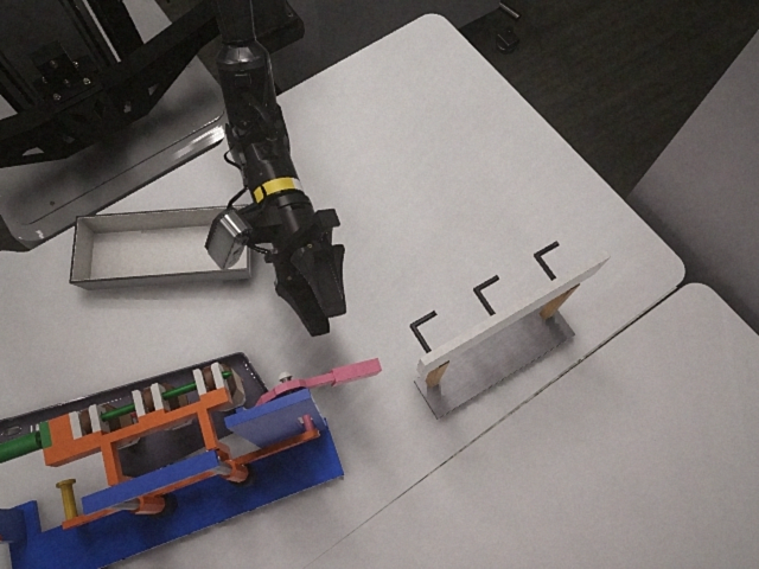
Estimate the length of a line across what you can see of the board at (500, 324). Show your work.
Actual size ≈ 25.1 cm
Edge pixels: (419, 374), (609, 258)
Apparent size = √((609 - 419)² + (374 - 258)²) = 223 px
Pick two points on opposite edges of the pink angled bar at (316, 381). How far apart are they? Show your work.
Actual size ≈ 12.3 cm
Edge pixels: (261, 396), (380, 365)
Apparent size = √((380 - 261)² + (396 - 365)²) = 123 px
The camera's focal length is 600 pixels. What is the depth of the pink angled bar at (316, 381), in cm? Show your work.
Depth = focal length × actual size / apparent size = 600 × 12.3 / 123 = 60.0 cm
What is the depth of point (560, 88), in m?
1.89
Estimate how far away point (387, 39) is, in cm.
100.1
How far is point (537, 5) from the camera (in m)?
2.00
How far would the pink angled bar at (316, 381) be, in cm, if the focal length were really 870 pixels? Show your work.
Depth = focal length × actual size / apparent size = 870 × 12.3 / 123 = 87.0 cm
